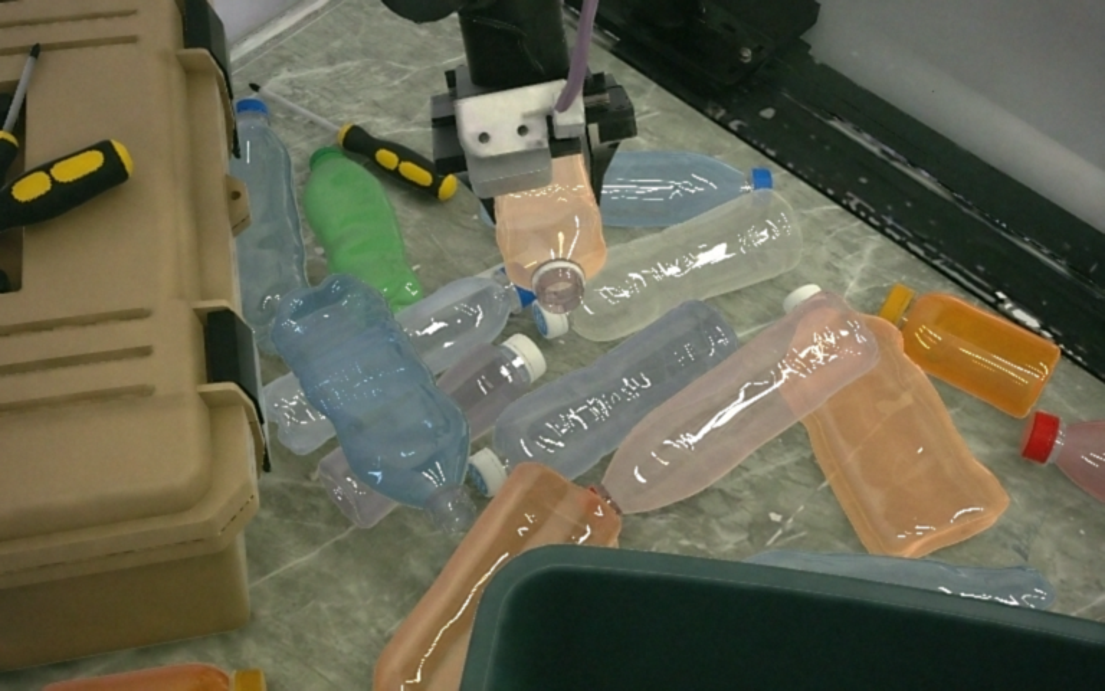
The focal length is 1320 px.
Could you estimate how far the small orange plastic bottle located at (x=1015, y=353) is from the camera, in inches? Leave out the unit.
36
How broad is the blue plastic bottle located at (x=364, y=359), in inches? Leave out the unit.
3
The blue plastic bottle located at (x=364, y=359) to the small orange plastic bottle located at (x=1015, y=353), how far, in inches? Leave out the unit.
18
